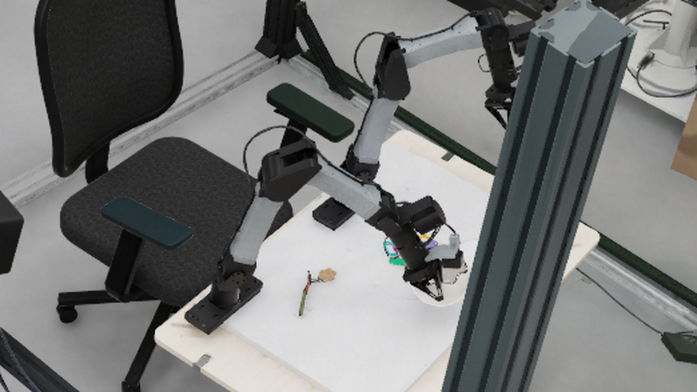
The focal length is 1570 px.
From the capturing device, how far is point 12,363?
278.8 centimetres

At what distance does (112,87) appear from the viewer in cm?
395.1

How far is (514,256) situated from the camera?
173.7cm

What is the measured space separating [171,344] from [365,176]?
623 millimetres

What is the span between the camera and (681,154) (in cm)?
502.9

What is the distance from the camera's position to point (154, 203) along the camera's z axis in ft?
13.075

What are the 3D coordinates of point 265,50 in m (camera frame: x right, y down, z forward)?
(-0.277, -0.485, 5.197)

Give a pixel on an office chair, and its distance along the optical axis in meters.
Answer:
(168, 254), 3.853 meters

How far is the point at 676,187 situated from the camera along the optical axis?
5.012 meters

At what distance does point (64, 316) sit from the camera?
13.802ft

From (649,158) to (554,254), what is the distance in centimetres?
344.1

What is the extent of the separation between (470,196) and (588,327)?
819 mm

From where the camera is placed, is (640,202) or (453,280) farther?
(640,202)

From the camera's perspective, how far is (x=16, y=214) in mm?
2697

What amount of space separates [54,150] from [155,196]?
327mm

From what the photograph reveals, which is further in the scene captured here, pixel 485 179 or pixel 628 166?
pixel 628 166

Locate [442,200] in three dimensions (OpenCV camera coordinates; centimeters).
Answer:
(23.0, 1.1, 383.4)
